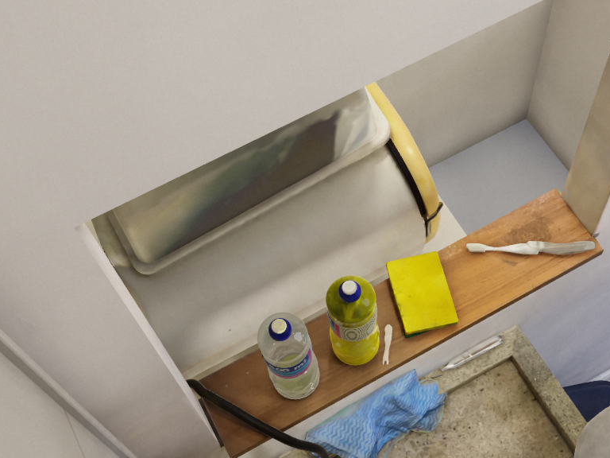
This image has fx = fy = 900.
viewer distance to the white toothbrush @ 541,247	1.27 m
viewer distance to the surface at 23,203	0.61 m
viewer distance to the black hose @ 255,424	1.18 m
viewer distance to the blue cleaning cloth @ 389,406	1.38 m
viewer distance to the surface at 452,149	2.61 m
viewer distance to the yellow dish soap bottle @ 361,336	1.13 m
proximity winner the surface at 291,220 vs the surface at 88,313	the surface at 88,313
